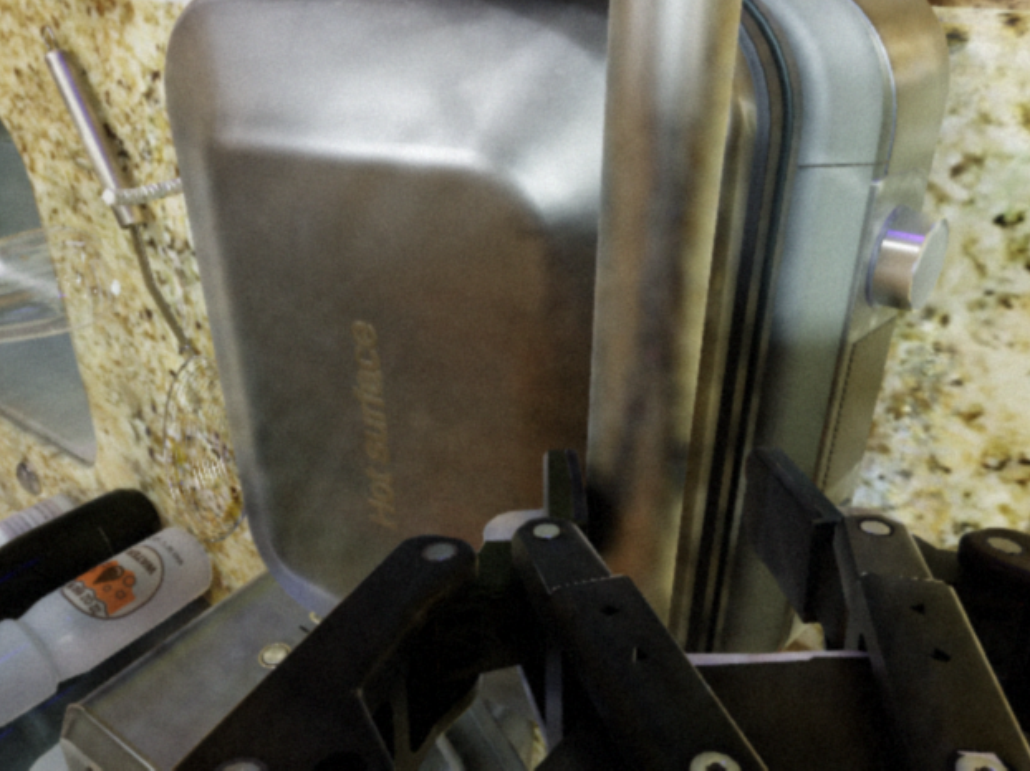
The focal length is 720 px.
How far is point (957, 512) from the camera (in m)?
0.31
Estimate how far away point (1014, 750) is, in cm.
7.1
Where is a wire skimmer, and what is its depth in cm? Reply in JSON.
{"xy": [111, 166], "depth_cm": 52.4}
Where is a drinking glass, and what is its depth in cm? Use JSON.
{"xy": [4, 303], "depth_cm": 51.8}
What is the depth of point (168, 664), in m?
0.49
